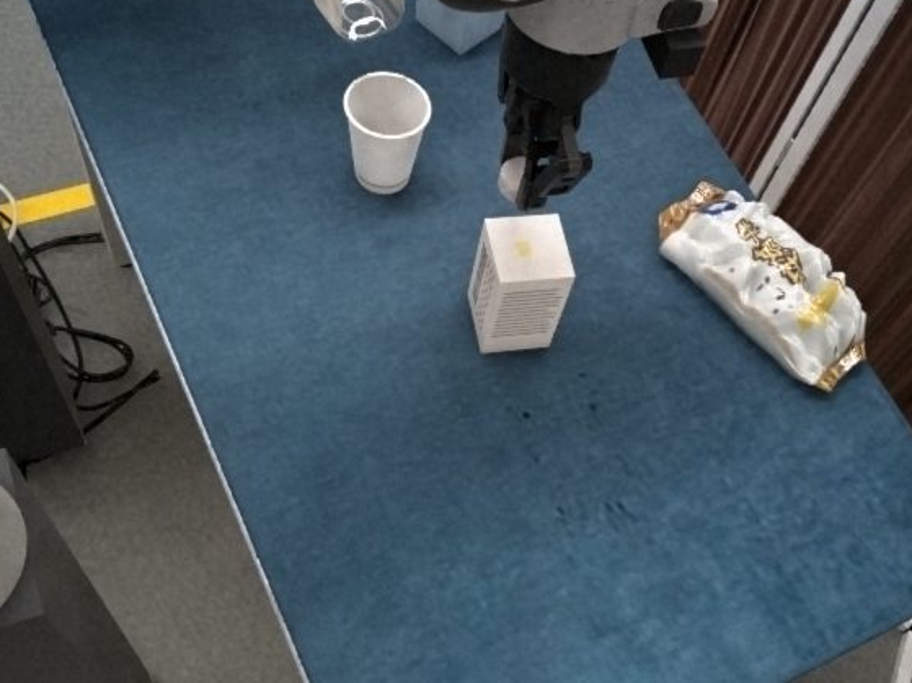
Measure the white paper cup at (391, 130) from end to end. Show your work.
Real size ~ 10.4 cm
Opposite edges: (381, 72), (401, 188)
Apparent size = sqrt((401 - 381)**2 + (188 - 72)**2) = 118 px
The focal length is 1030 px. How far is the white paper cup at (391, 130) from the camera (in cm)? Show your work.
Depth = focal length * real size / apparent size = 1030 * 10.4 / 118 = 90.8 cm
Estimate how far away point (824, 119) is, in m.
1.180
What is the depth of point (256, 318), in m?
0.876
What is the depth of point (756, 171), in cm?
134.1
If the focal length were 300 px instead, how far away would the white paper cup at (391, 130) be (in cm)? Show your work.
Depth = focal length * real size / apparent size = 300 * 10.4 / 118 = 26.4 cm
